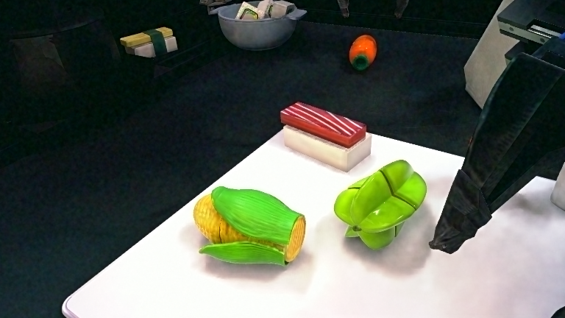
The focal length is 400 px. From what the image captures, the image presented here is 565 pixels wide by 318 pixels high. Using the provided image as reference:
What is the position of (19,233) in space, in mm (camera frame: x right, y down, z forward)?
(-199, 57, 306)

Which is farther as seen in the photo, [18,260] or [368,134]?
[368,134]

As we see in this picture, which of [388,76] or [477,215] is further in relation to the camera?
[388,76]

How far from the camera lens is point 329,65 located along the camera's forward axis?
0.56 meters

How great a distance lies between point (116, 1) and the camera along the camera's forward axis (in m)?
0.68

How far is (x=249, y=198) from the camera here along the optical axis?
24.6 cm

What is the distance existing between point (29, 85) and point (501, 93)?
0.44 metres

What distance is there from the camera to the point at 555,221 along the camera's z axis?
0.904ft

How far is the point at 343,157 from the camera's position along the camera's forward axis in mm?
331

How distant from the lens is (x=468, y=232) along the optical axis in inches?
6.22

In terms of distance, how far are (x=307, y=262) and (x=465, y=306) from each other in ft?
0.31

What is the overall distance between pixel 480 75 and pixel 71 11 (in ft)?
1.52

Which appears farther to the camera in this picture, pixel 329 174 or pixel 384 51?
pixel 384 51

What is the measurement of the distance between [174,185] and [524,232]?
0.872 feet

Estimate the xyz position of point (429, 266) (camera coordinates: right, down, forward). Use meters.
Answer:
(0.091, 0.066, 0.249)

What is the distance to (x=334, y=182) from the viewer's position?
32.6 cm

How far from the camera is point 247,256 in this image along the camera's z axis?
0.24m
